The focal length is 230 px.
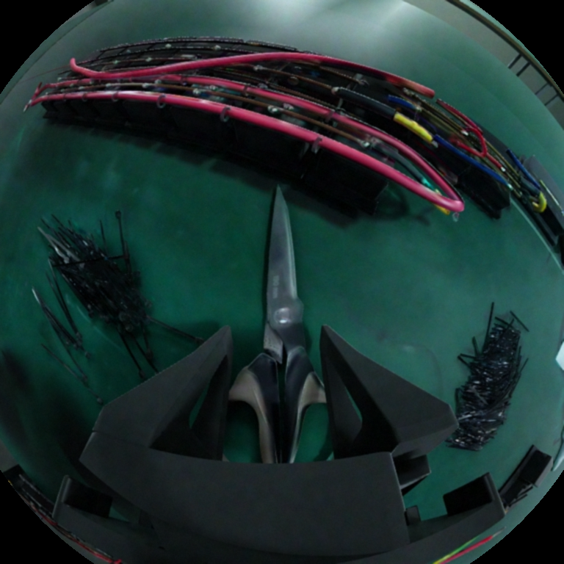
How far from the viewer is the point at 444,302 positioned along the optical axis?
13.0cm

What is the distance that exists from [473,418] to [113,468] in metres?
0.217

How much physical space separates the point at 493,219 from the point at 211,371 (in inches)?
9.19

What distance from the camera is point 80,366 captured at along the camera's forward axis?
0.120 metres

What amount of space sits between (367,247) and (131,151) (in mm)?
189

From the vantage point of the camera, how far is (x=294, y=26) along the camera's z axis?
16.0 cm

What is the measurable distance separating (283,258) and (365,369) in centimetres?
7.6

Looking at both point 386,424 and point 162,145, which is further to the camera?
point 162,145

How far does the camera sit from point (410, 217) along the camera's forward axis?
0.135m

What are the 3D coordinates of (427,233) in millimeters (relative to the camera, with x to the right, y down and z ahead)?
(99, -33, 134)

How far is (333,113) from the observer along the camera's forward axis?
9.9 cm

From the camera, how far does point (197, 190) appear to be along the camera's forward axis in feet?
0.439

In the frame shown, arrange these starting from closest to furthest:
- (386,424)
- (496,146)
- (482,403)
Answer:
(386,424) → (482,403) → (496,146)

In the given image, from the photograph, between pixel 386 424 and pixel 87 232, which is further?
pixel 87 232

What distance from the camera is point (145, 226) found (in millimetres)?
131

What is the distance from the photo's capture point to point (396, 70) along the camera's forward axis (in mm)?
154

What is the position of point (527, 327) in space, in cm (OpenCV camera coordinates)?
(23.3, 4.4, 13.0)
